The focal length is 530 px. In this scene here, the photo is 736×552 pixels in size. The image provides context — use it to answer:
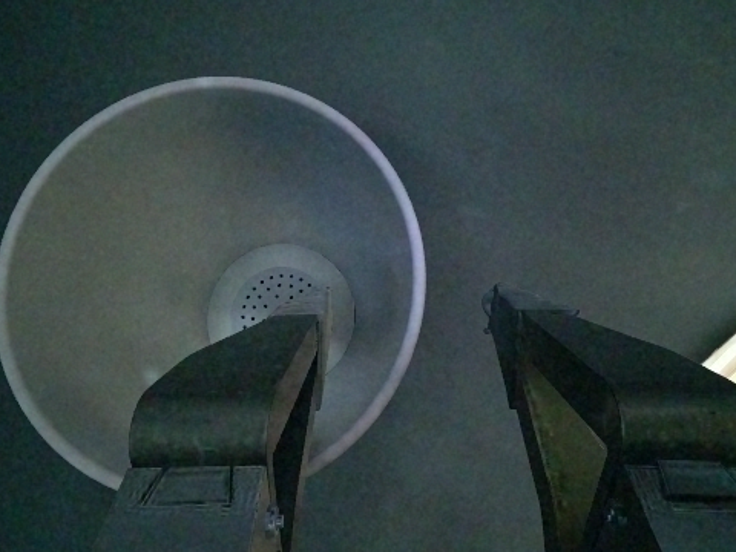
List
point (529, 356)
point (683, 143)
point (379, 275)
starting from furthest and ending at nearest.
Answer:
point (683, 143), point (379, 275), point (529, 356)

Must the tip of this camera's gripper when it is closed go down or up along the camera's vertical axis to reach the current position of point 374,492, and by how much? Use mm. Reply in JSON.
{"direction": "down", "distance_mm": 96}

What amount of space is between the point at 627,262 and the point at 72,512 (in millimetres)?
291

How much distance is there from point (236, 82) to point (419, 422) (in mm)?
168

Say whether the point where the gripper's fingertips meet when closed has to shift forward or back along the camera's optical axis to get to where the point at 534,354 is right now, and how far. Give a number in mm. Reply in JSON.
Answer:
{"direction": "back", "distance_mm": 39}

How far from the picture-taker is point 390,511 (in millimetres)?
242

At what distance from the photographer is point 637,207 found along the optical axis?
0.866ft

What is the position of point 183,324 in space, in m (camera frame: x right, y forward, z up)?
(-0.084, 0.243, -0.022)

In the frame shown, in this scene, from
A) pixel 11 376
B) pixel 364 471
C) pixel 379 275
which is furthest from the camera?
pixel 364 471

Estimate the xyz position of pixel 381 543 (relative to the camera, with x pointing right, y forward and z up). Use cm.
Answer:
(0.6, 24.0, -12.2)

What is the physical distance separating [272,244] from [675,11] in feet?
0.829

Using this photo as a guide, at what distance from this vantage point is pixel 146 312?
22.4 centimetres

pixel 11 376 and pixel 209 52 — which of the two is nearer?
pixel 11 376

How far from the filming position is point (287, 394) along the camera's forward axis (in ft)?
0.295

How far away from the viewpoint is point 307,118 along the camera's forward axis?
0.167 metres

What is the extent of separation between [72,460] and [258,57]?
22.2cm

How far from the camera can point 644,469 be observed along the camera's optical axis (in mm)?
72

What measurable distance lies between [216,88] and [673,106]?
0.238m

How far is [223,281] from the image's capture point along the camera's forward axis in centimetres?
25.7

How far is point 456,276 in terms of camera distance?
0.856 feet

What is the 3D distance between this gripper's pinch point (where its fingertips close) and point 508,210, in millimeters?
134

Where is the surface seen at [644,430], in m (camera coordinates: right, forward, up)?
(0.039, 0.072, -0.022)

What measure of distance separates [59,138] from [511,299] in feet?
0.858

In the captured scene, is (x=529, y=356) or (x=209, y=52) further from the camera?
(x=209, y=52)

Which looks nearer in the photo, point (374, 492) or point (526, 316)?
point (526, 316)

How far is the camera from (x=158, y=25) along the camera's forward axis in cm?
29.2

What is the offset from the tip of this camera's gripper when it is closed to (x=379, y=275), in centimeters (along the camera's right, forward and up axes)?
(-0.7, 7.3, 0.5)
